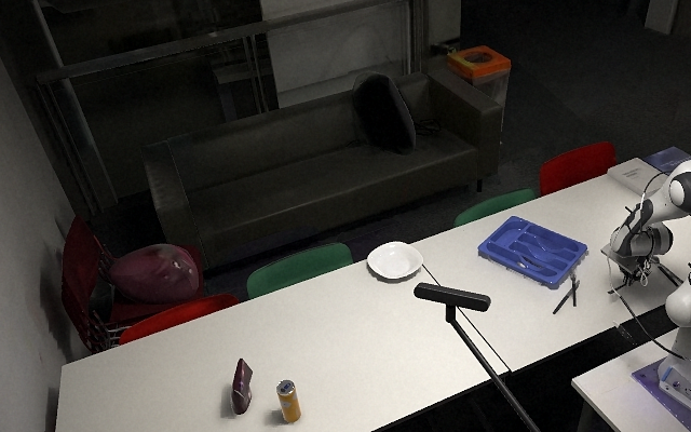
What is the depth value of the dark red package seen at (238,402)?
A) 1.23 meters B) 1.84 meters C) 2.74 meters
Answer: B
Is the orange can seen at (289,408) further back in the scene than the blue cutlery tray seen at (529,245)?
A) Yes B) No
Answer: B
What's the range from the camera to point (470,230)?
A) 0.80 meters B) 2.51 meters C) 0.45 meters D) 1.42 meters
Answer: B
Tell me the distance from the viewpoint to the white bowl seen at (379,260).
A) 1.27 meters B) 0.67 meters C) 2.40 meters D) 4.53 meters
Answer: C
Does the camera see point (215,368) at a greater distance than point (545,184)?
A) No B) Yes
Answer: A
